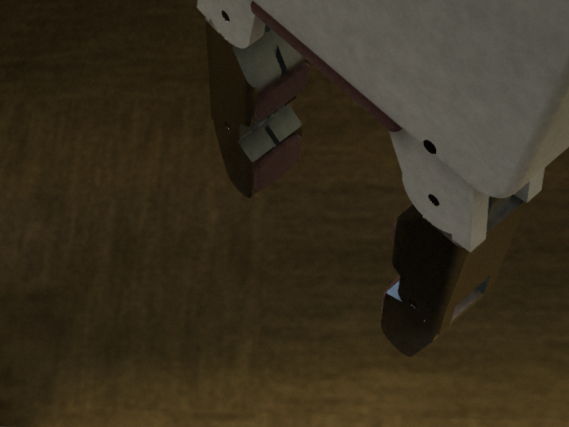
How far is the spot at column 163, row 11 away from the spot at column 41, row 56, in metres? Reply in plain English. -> 0.2 meters or so.
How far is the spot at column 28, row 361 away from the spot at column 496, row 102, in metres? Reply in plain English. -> 1.1 meters or so.
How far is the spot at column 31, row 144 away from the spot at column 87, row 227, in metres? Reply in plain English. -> 0.2 meters or so.
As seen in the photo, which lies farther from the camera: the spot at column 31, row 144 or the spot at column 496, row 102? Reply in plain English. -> My answer is the spot at column 31, row 144.
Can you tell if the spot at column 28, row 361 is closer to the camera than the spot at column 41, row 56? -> yep
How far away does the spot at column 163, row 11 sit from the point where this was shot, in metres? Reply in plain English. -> Roughly 1.4 meters from the viewpoint.
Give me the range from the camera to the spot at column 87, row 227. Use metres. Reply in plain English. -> About 1.3 meters from the camera.
